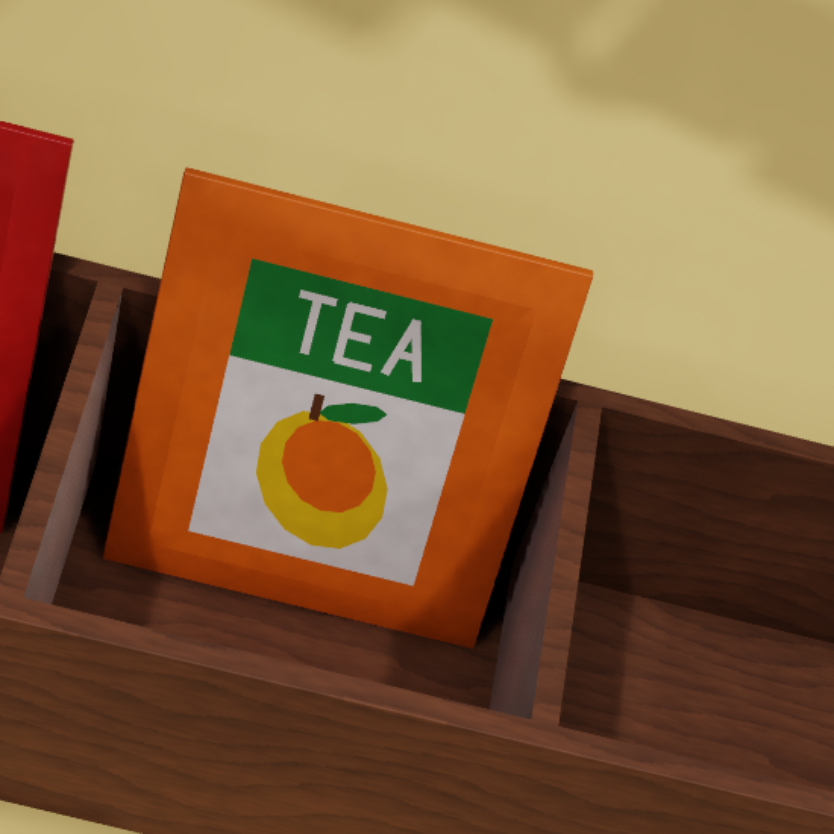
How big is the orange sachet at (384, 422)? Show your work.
Actual size ≈ 6.4 cm
Opposite edges: (142, 362), (533, 460)
Size in the image = √((533 − 142)² + (460 − 362)²) = 403 px
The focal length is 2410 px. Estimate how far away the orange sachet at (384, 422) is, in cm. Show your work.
Depth = focal length × actual size / size in the image = 2410 × 6.4 / 403 = 38.3 cm
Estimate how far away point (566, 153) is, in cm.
49.3
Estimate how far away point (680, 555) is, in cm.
40.9
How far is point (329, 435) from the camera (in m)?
0.382
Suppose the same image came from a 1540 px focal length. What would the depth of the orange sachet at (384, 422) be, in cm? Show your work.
Depth = focal length × actual size / size in the image = 1540 × 6.4 / 403 = 24.5 cm
